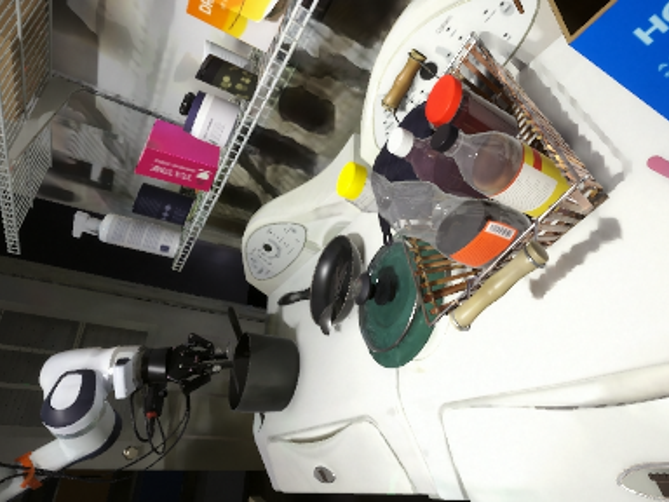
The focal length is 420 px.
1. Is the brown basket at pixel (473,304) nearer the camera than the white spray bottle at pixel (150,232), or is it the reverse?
The brown basket.
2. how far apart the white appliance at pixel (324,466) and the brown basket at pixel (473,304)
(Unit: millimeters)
692 millimeters.
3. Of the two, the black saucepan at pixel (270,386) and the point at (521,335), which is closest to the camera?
The point at (521,335).
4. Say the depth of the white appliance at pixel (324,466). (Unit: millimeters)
901 millimeters.
